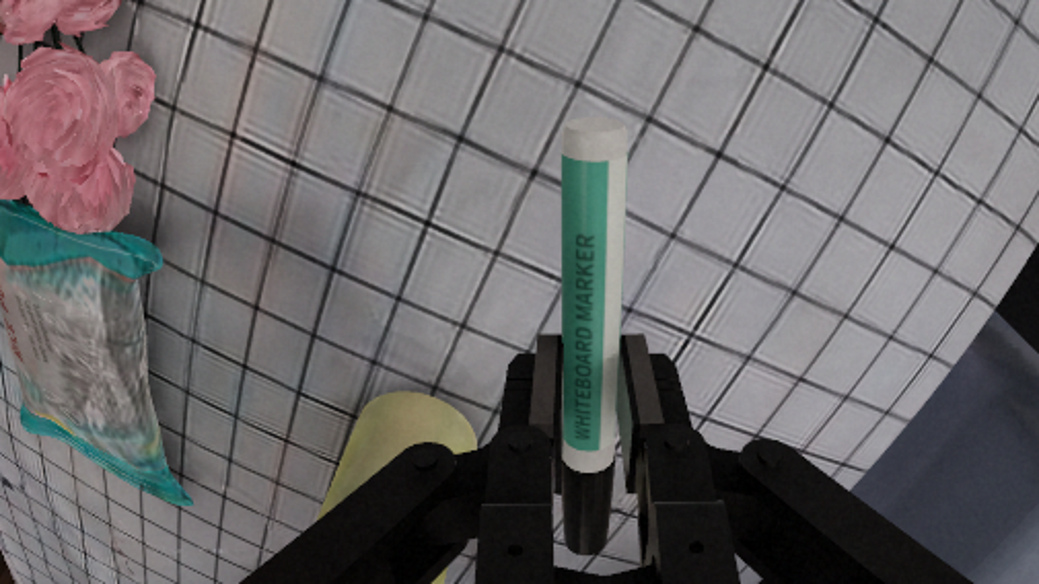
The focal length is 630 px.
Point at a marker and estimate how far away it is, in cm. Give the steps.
Position in the image: (587, 418)
Edges: (562, 295), (620, 295)
Size in the image = 620 - 562 = 58 px
Actual size ≈ 1.4 cm
Depth = focal length · actual size / size in the image = 630 · 1.4 / 58 = 15.2 cm
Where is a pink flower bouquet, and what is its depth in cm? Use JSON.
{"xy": [68, 107], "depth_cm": 20.4}
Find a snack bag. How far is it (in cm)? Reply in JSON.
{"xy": [85, 356], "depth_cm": 30.3}
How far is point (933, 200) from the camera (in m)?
0.302
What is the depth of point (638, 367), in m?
0.144
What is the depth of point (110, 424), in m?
0.325
